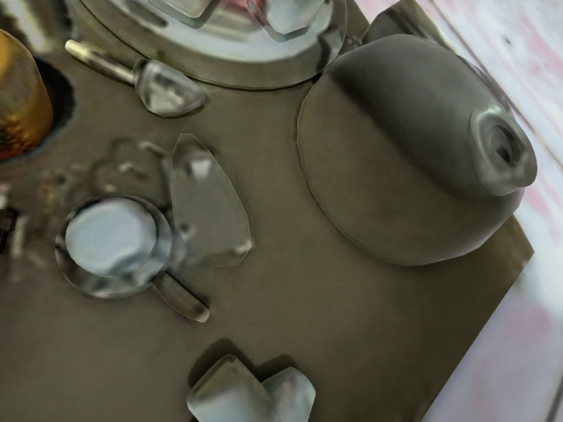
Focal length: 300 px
1. Checking: how far is the grey dome cover at (458, 156) from my camera right now? Answer in a sentence.
In this image, the depth of the grey dome cover at (458, 156) is roughly 0.092m.
2. What distance is the spot at (105, 363) from the camera at? Tell me briefly.
The spot at (105, 363) sits 0.080m from the camera.
3. is the spot at (466, 267) more distant from the lens than the spot at (305, 9)
Reply YES or NO.
YES.
4. What's the as-the-crow-flies distance from the grey dome cover at (458, 156) to the spot at (466, 267)? Answer in a sentence.
The actual distance between the grey dome cover at (458, 156) and the spot at (466, 267) is close to 0.070m.
5. Check: the spot at (71, 293) nearer than 0.04m to camera? Reply YES or NO.
NO.
6. Which sits closer to the camera, the spot at (474, 298) or the spot at (93, 97), in this frame? Answer in a sentence.
Of the spot at (474, 298) and the spot at (93, 97), the camera is closer to the spot at (93, 97).
7. Work out how far the spot at (70, 30) is from the camera's viewpoint. Answer in a sentence.
The spot at (70, 30) has a depth from the camera of 0.103m.
8. The spot at (93, 97) from the spot at (70, 30), distance? Answer in a sentence.
The spot at (70, 30) lies at a distance from the spot at (93, 97) of about 0.028m.
